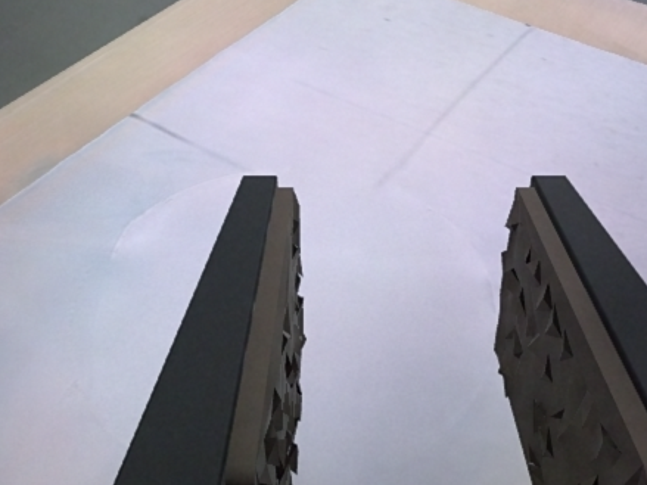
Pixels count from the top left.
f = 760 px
(1) Looking at this photo, is the spot at (476,276) or the spot at (566,143) farther from where the picture was taken?
Solution: spot at (566,143)
(2) Work out which of the spot at (242,373) and the spot at (36,81) is closer to the camera.
Solution: spot at (242,373)
(3) Farther one, the spot at (139,378) or the spot at (635,482)?
Solution: spot at (139,378)
(4) How far is the spot at (566,143) away from the spot at (242,373) (m)?
Solution: 0.346
(5) Report the depth value at the spot at (625,99). Give it in m.
Solution: 0.401
